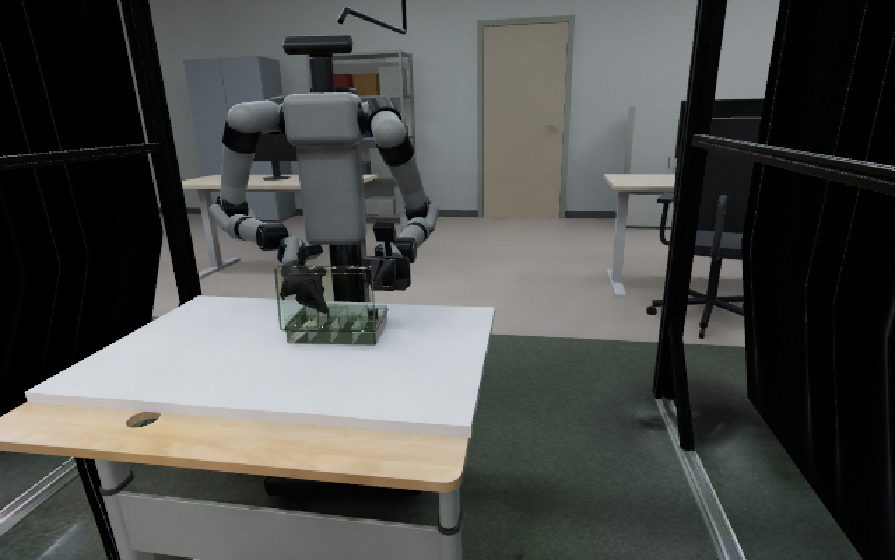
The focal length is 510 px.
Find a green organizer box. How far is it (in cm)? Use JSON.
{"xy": [323, 301], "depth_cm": 101.5}
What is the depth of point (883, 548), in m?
1.24
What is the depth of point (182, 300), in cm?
225.7
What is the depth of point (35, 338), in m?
1.84
